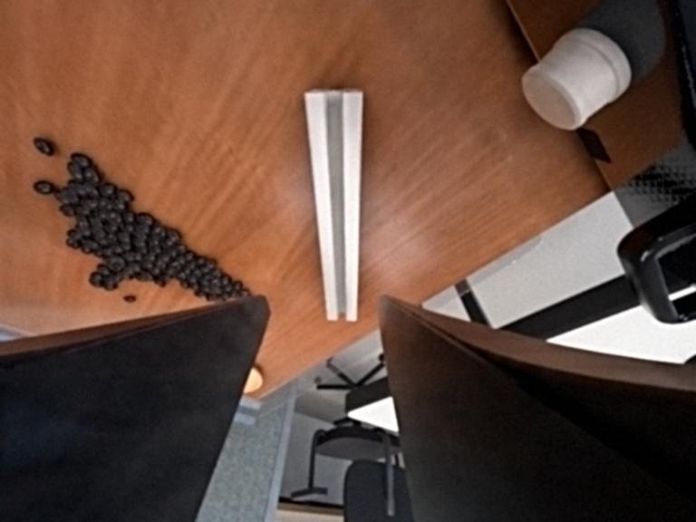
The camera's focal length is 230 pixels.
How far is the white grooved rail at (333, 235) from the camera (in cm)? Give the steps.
Physical span ≈ 13.0 cm
Endpoints: (333, 90), (333, 319)
Apparent span = 319 - 90 = 229 px
Distance = focal length * physical span / apparent span = 230 * 13.0 / 229 = 13.1 cm
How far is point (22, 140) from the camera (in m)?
0.116
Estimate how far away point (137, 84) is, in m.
0.101
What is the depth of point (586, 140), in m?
0.106
